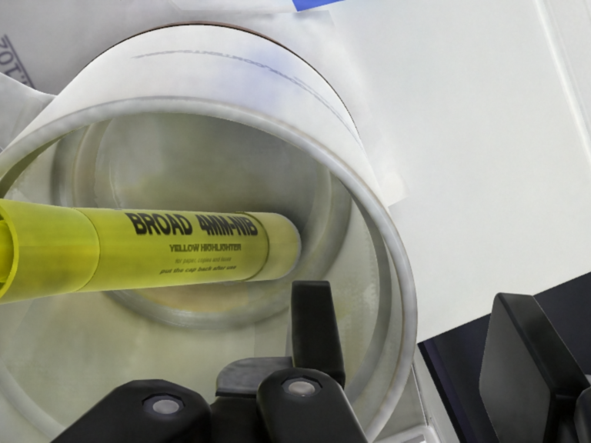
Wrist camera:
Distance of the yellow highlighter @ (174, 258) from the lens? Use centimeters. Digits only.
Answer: 19.2
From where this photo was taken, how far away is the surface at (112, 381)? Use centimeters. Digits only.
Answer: 21.5
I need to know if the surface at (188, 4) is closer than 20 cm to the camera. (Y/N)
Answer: N
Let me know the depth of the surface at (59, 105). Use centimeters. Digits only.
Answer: 16.9
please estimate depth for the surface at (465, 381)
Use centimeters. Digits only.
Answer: 46.5
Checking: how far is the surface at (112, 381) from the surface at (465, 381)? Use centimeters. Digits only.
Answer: 28.5
